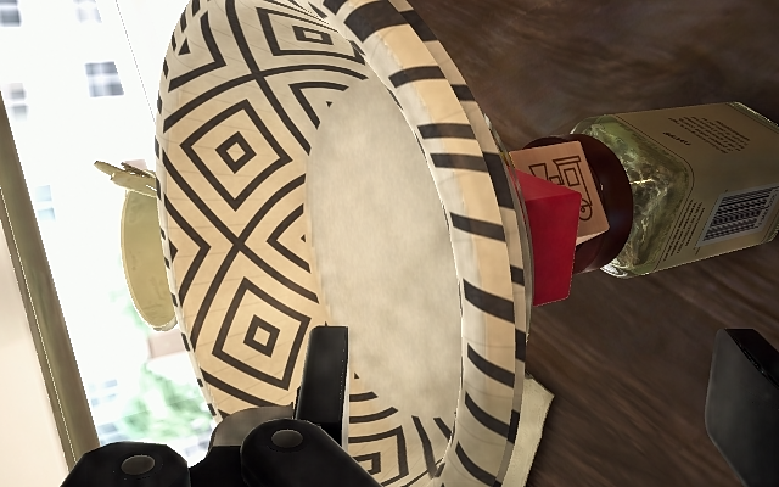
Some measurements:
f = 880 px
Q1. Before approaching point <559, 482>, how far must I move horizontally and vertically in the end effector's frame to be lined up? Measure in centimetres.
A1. 6.9 to the right, 18.0 down

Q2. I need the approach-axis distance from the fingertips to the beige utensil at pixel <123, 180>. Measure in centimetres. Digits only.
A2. 27.2

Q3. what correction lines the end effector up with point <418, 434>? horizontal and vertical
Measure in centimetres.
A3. 1.6 to the left, 4.5 down

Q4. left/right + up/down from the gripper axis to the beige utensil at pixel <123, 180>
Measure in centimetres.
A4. 14.8 to the left, 2.8 down

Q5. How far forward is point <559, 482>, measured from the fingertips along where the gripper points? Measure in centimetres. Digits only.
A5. 23.7

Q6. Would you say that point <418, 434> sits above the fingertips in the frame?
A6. no

